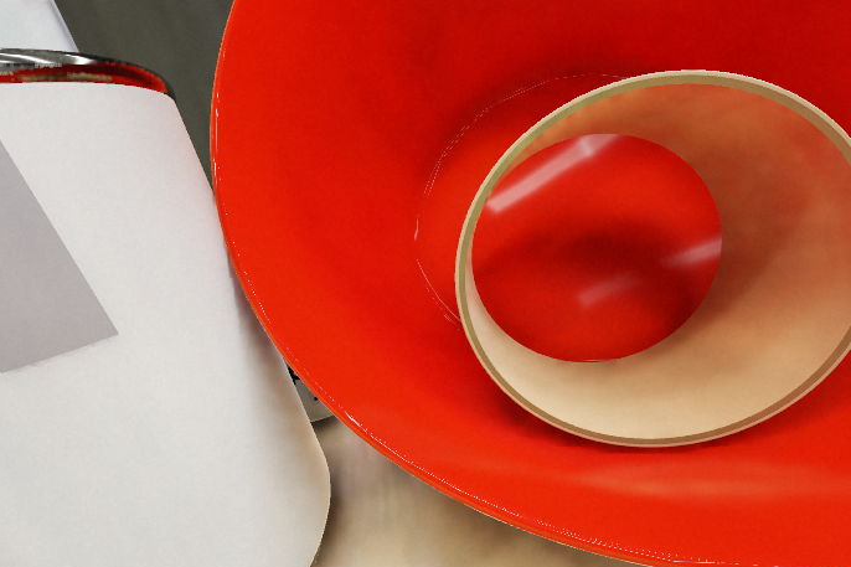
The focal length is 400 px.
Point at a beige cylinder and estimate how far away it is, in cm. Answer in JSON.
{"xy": [748, 309], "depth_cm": 8.5}
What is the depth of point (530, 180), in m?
0.129
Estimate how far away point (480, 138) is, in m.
0.137
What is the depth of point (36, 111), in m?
0.043
